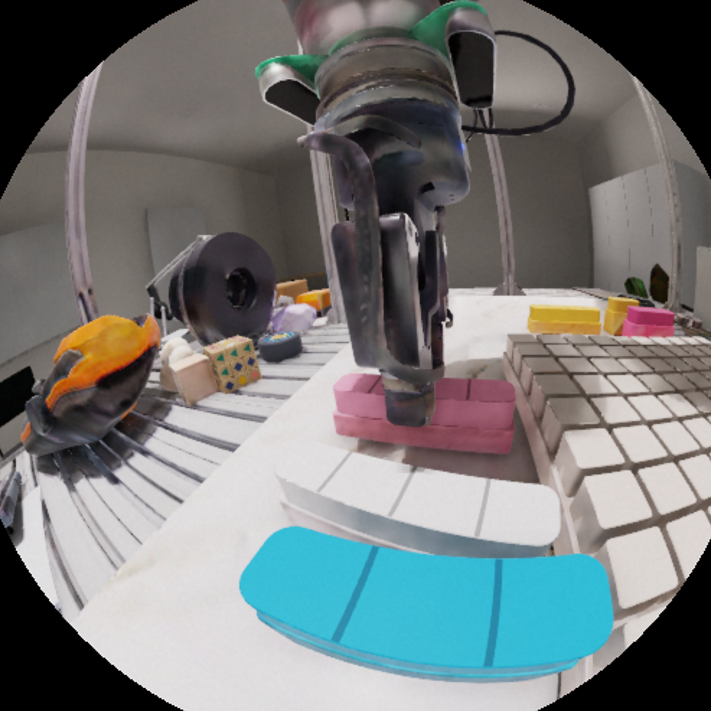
The wooden puzzle cube at pixel 232,367 sits 30.6 cm from the camera.
How much farther the light wooden cube at pixel 188,377 is than the spot at 635,421 from the camera: 19.4 cm.
Taking the spot at 378,522 as the reference, the spot at 202,293 is farther away by 31.6 cm.
The picture puts the spot at 238,241 at a depth of 45.7 cm.
The black round puck at pixel 289,349 is at a depth of 39.1 cm.
Between the spot at 286,573 and the spot at 235,328, the object deeper in the scene is the spot at 235,328.
The camera is separated from the spot at 413,121 by 8.9 cm.
The 3D distance between the spot at 635,421 and the black round puck at pixel 289,349 comes to 39.5 cm.
